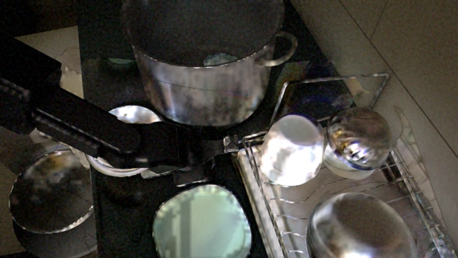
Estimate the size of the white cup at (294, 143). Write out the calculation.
Actual span ≈ 14.0 cm
Opposite edges: (282, 185), (304, 113)
Apparent span = √((304 - 282)² + (185 - 113)²) = 75 px
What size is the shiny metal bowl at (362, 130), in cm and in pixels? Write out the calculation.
Actual span ≈ 11.3 cm
Opposite edges: (327, 138), (392, 138)
Apparent span = 392 - 327 = 65 px
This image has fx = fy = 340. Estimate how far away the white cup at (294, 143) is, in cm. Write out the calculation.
Distance = focal length × actual span / apparent span = 340 × 14.0 / 75 = 63.5 cm
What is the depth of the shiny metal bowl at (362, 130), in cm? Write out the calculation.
Distance = focal length × actual span / apparent span = 340 × 11.3 / 65 = 59.1 cm
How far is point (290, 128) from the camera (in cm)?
61.9
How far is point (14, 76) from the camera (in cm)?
44.8
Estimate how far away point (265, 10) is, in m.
0.750
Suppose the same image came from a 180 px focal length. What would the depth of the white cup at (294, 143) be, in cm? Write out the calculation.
Distance = focal length × actual span / apparent span = 180 × 14.0 / 75 = 33.6 cm
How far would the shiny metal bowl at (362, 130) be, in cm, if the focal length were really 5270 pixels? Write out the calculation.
Distance = focal length × actual span / apparent span = 5270 × 11.3 / 65 = 916.2 cm
